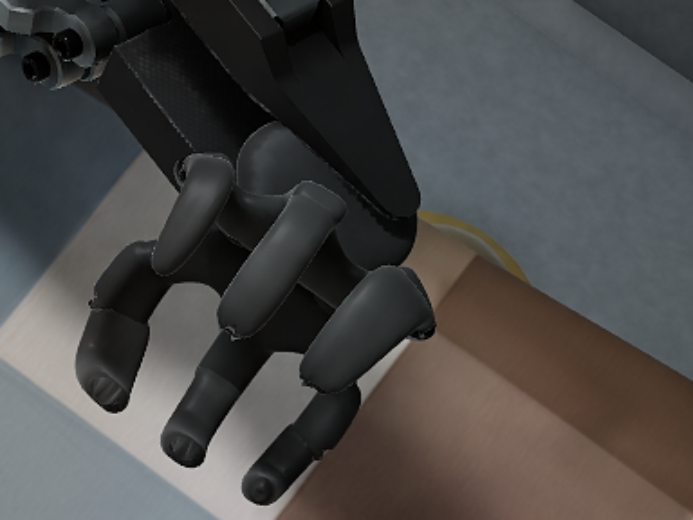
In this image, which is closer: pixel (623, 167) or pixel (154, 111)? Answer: Pixel (154, 111).
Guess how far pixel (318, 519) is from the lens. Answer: 0.670 meters.
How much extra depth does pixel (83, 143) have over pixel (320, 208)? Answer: 0.165 meters.
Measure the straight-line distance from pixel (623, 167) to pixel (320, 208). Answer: 0.431 meters.
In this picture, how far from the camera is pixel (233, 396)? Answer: 0.582 meters.
